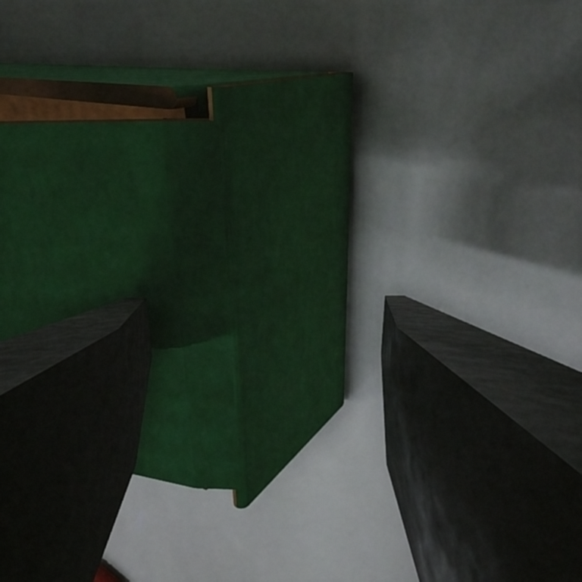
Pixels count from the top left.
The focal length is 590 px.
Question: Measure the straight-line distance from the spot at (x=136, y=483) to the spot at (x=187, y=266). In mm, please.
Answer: 126 mm

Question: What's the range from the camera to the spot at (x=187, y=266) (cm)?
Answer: 7.1 cm

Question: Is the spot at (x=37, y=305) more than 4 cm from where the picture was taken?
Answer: yes

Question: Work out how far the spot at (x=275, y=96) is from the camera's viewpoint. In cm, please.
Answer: 7.2 cm

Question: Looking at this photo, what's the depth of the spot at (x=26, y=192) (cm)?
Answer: 7.3 cm

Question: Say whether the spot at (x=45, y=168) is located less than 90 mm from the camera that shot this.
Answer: yes

